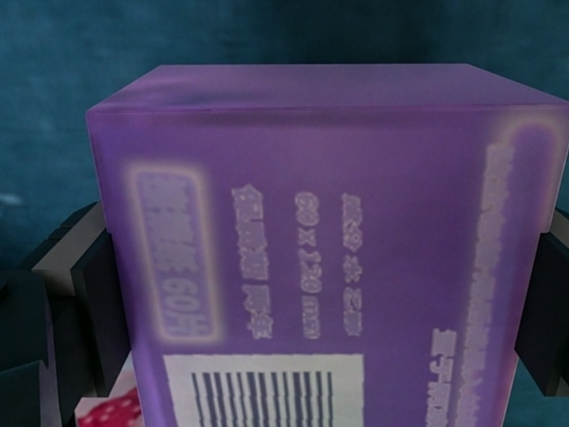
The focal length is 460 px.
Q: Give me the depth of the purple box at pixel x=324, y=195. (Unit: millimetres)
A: approx. 67 mm
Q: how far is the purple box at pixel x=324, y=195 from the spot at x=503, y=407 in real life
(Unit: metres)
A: approx. 0.053 m
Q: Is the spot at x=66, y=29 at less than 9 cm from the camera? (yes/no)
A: no
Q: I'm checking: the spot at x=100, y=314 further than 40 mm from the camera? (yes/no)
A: yes
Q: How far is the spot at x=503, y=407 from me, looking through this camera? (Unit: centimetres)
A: approx. 8.4 cm
